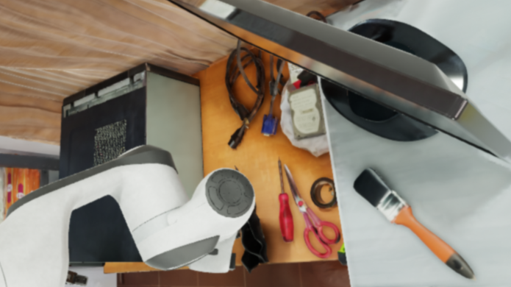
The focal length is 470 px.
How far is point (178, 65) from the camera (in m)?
1.191
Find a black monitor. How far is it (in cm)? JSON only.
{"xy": [401, 92], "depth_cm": 36.8}
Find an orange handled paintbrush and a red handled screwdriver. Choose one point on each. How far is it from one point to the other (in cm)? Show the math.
Orange handled paintbrush: pixel (378, 193), depth ≈ 72.2 cm
Red handled screwdriver: pixel (284, 213), depth ≈ 94.0 cm
Offset across the image ≈ 12.8 cm
Depth offset = 94.0 - 72.2 = 21.8 cm
Total distance = √(offset across the image² + depth offset²) = √(12.8² + 21.8²) = 25.3 cm
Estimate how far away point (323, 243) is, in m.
0.887
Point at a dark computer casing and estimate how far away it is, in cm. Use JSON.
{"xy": [90, 118], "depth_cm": 120.3}
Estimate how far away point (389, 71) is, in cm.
37.7
